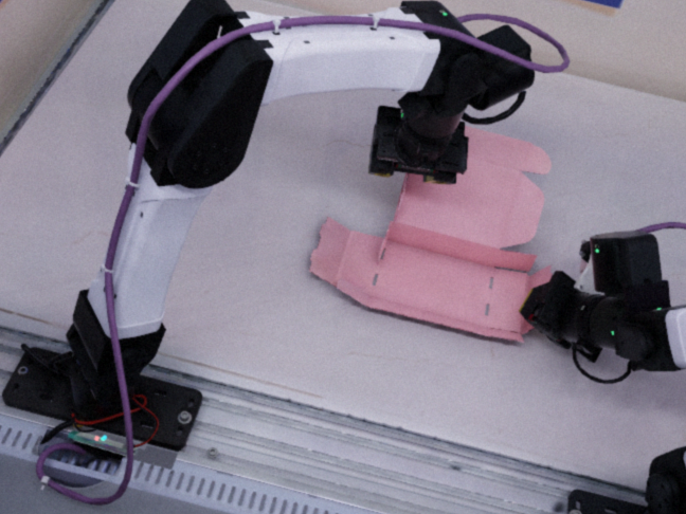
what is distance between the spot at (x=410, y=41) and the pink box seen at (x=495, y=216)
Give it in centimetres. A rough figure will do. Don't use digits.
Forty-one centimetres

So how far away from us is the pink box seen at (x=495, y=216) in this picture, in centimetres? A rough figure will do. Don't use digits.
One hundred nine centimetres

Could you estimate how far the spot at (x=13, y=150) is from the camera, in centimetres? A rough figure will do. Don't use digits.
One hundred sixteen centimetres

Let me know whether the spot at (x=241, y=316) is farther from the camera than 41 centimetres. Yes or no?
Yes

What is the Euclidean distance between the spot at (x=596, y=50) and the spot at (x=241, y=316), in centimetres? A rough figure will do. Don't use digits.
Seventy-six centimetres

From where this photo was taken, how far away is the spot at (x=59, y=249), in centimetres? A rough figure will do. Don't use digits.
One hundred six centimetres

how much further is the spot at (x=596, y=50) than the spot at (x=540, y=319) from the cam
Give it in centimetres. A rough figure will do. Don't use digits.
Forty-one centimetres

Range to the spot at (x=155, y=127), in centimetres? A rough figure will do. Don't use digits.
Sixty-seven centimetres

